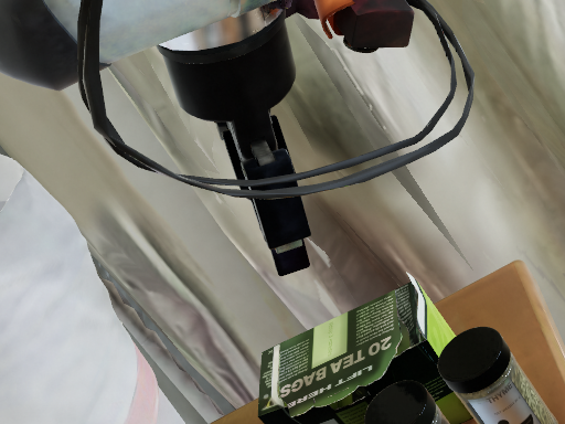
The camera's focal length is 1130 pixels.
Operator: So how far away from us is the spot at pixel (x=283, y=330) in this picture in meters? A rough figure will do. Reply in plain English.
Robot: Roughly 1.4 metres.
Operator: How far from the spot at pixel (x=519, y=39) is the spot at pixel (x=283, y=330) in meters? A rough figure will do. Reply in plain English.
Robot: Roughly 0.5 metres in a straight line.
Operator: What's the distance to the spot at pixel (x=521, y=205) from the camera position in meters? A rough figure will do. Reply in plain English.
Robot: 1.4 metres or so.
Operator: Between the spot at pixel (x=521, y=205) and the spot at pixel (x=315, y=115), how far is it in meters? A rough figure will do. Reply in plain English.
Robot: Roughly 0.3 metres.
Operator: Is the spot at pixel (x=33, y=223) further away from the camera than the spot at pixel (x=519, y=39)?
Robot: No
